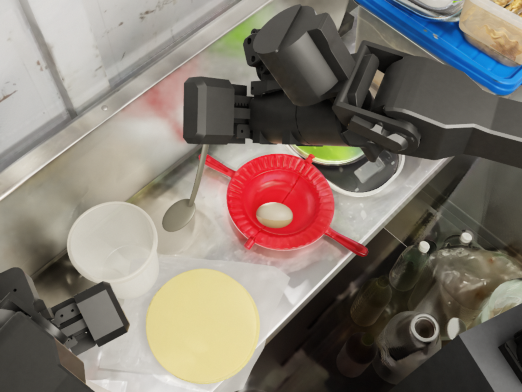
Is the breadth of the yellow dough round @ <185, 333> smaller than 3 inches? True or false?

False

